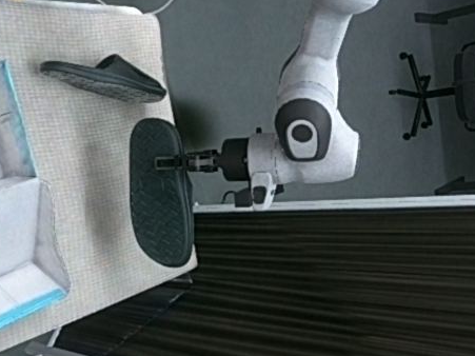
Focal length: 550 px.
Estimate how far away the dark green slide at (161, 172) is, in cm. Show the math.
True size ≈ 26.5 cm
Edge pixels: (161, 119), (161, 265)
Size in pixels = 265 - 119 = 146 px
Depth = focal length × true size / size in pixels = 550 × 26.5 / 146 = 99.8 cm
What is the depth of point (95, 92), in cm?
110.4
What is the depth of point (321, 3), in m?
0.696
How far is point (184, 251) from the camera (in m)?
0.984
